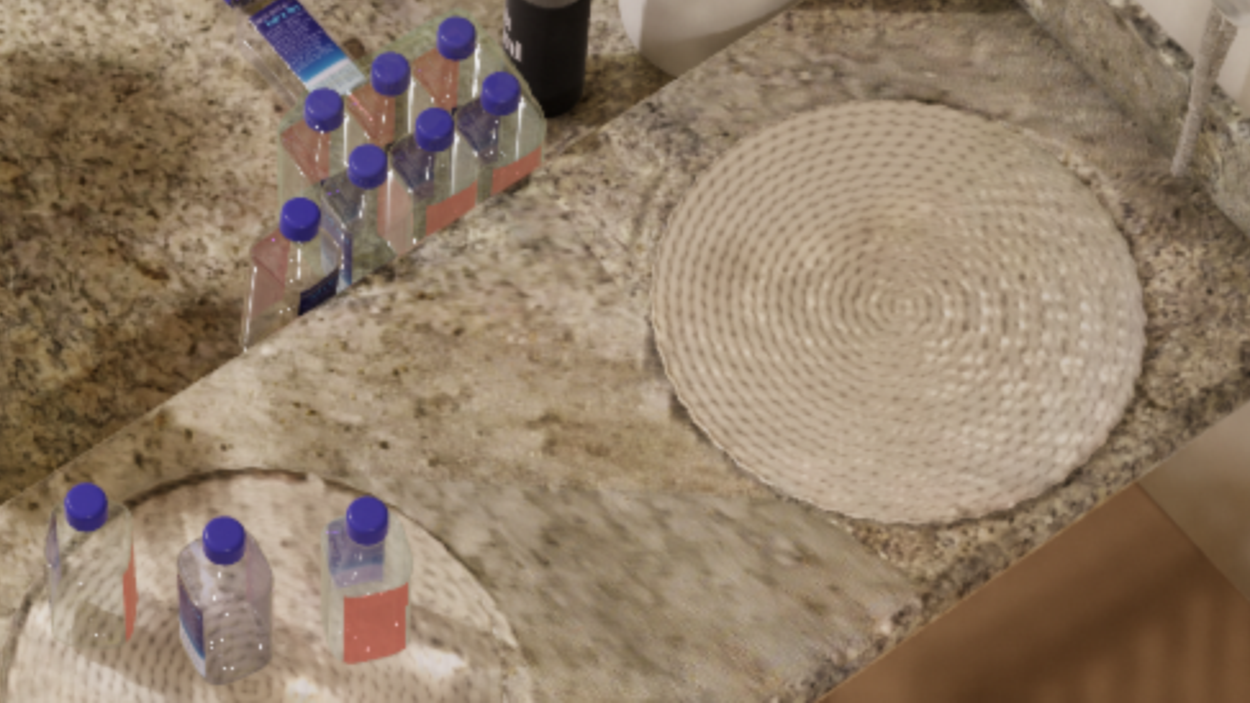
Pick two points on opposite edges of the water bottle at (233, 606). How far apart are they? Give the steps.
Physical size ≈ 7.0 cm
Edge pixels: (180, 610), (274, 604)
Size in the image = √((274 - 180)² + (610 - 604)²) = 94 px
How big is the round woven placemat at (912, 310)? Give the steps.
Physical size ≈ 38.0 cm
Edge pixels: (651, 310), (1144, 310)
Size in the image = 1144 - 651 = 493 px
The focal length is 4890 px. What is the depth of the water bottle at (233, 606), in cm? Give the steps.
Depth = focal length · physical size / size in the image = 4890 · 7.0 / 94 = 364.1 cm
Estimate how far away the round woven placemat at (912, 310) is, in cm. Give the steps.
Depth = focal length · physical size / size in the image = 4890 · 38.0 / 493 = 376.9 cm
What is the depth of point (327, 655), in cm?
359.6
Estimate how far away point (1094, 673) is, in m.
3.93
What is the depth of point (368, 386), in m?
3.72
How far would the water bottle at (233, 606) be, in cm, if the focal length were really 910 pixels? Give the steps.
Depth = focal length · physical size / size in the image = 910 · 7.0 / 94 = 67.8 cm
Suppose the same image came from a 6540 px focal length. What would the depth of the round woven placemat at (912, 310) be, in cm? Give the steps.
Depth = focal length · physical size / size in the image = 6540 · 38.0 / 493 = 504.1 cm
